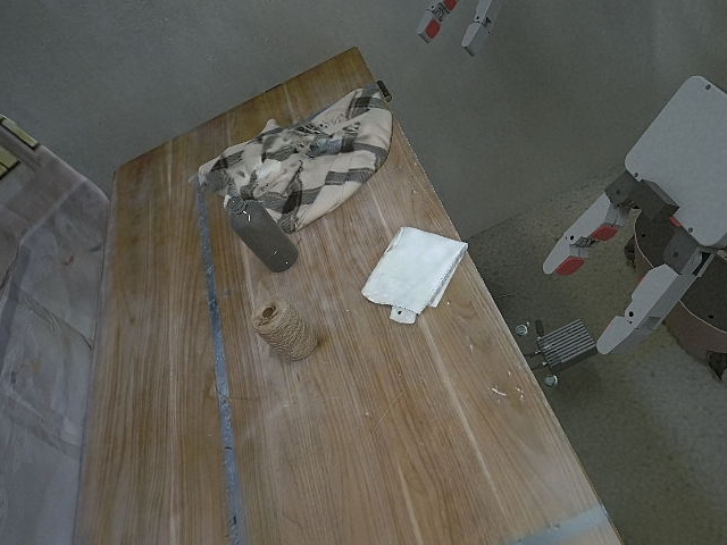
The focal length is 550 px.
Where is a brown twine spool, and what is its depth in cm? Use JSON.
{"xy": [287, 338], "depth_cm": 85.5}
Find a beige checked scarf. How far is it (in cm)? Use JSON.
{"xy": [264, 170], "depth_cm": 117.4}
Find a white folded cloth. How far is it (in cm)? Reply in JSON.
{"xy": [419, 263], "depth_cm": 92.9}
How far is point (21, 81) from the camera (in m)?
1.28
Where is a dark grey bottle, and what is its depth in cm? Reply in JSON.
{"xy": [249, 211], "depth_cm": 94.1}
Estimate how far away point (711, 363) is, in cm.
145.7
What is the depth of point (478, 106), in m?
1.71
